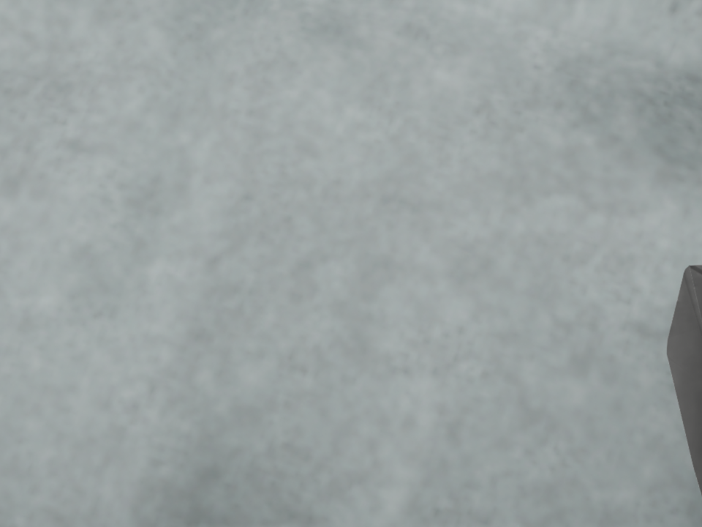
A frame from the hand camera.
(1) how far the point at column 156, row 187 from the point at column 630, row 414
A: 4 in
B: 1 in
C: 2 in
Solution: A
(2) Give me the range from the camera to the point at column 563, row 441.
A: 4 in
B: 7 in
Solution: B
(3) Let me check the distance from the point at column 662, row 413 to the point at column 284, row 434.
A: 3 in
B: 1 in
C: 2 in
Solution: A
(4) The point at column 663, row 166 to the point at column 563, row 441, how far?
A: 1 in
B: 2 in
Solution: B
(5) How far off is the point at column 663, row 166 from whoever took this picture?
A: 14 in
B: 8 in
C: 28 in
Solution: B
